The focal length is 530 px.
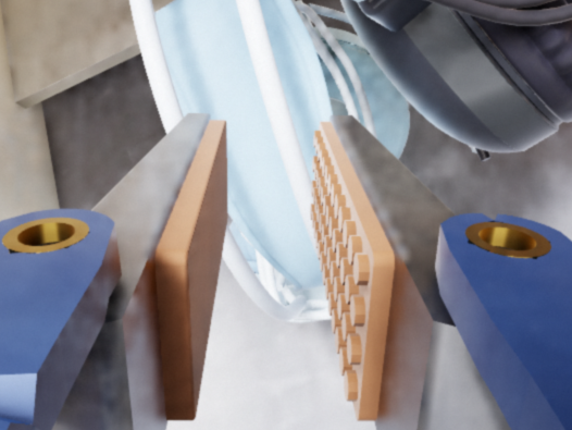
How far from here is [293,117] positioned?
166mm

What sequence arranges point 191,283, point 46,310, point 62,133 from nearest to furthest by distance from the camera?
point 46,310
point 191,283
point 62,133

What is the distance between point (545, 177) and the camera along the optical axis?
0.315 m

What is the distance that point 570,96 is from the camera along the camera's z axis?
15.3 cm

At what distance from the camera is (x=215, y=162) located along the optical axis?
7.6cm

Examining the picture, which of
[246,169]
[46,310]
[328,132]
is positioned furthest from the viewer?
[246,169]

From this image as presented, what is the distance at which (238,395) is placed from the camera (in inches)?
13.00

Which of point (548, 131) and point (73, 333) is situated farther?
point (548, 131)

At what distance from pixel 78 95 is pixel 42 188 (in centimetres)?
8.8

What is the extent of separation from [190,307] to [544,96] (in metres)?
0.137

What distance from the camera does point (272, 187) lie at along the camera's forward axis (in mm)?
174

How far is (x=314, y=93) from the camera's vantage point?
16.6 centimetres

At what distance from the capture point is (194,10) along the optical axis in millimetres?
157

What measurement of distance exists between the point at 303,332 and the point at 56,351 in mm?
309

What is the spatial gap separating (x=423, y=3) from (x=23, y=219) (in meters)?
0.127

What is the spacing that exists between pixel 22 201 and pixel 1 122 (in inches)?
2.44

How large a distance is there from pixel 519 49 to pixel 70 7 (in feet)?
1.226

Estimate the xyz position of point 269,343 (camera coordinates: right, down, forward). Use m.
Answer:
(-0.011, 0.079, 0.333)

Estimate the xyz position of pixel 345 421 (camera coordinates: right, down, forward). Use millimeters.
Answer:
(34, 118, 310)

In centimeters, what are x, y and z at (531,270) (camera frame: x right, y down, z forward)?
(1.6, 0.4, 3.6)

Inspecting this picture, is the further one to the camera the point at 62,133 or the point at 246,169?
the point at 62,133

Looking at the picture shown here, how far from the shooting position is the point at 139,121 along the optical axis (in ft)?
1.326

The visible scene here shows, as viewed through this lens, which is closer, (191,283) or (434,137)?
(191,283)
